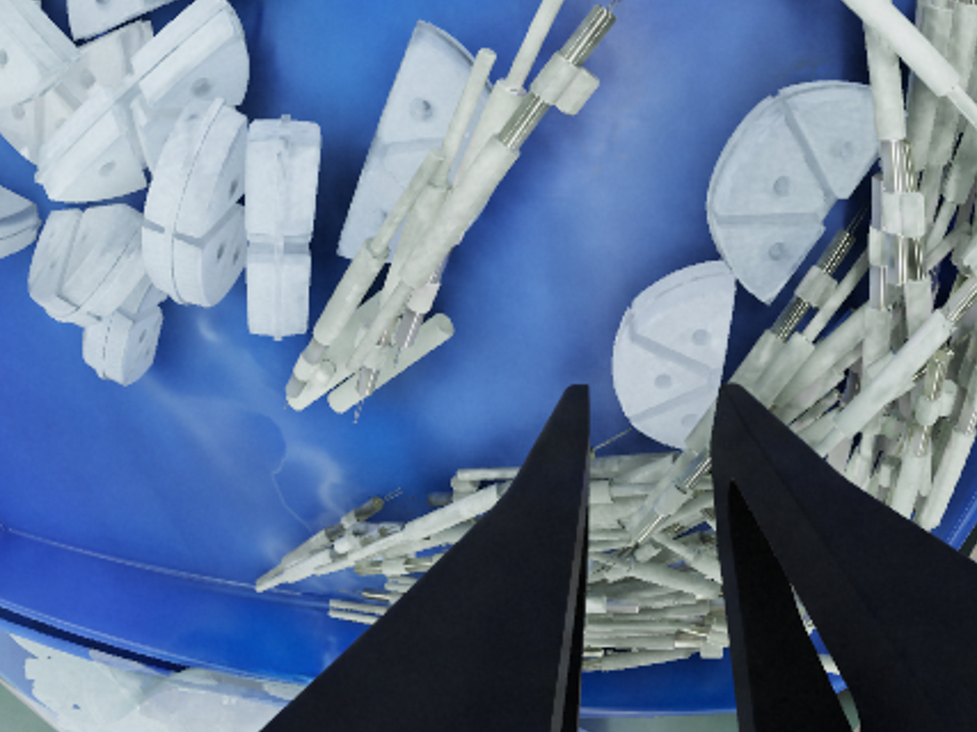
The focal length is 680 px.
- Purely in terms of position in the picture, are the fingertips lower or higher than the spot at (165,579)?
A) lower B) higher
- B
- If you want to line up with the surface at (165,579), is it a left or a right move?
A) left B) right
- A
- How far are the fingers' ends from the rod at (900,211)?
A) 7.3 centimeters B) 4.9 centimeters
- B
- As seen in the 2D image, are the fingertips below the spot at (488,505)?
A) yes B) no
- B
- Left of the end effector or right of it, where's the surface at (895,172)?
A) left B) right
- B
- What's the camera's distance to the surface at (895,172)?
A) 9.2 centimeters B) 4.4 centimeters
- A
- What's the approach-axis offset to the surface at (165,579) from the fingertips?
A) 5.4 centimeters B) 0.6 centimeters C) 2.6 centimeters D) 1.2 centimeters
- C
